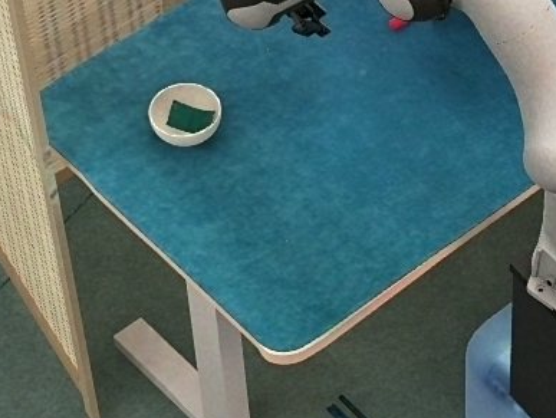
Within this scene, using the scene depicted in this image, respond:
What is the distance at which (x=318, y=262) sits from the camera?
3.876 meters

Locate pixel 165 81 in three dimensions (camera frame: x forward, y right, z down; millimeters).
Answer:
(4146, -189, -216)

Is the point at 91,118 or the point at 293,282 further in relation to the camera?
the point at 91,118

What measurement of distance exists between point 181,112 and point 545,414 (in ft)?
2.553

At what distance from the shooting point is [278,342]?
3779 millimetres

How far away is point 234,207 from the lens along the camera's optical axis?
3.958m

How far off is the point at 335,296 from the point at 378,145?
1.049 ft

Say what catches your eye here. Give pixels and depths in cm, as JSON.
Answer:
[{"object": "white bowl", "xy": [164, 99], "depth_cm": 406.2}]

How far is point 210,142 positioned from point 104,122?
0.612 ft

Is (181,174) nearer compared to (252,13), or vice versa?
(252,13)

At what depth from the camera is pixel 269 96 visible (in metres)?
4.110

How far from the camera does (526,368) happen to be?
4.013 meters

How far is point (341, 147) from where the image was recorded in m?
4.029

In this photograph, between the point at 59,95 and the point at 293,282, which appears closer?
the point at 293,282

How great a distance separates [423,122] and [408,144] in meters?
0.053

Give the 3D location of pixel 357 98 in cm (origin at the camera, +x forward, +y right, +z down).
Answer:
(409.8, 13.2, -18.5)

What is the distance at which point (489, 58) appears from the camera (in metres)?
4.141

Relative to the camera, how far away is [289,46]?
4.183 m
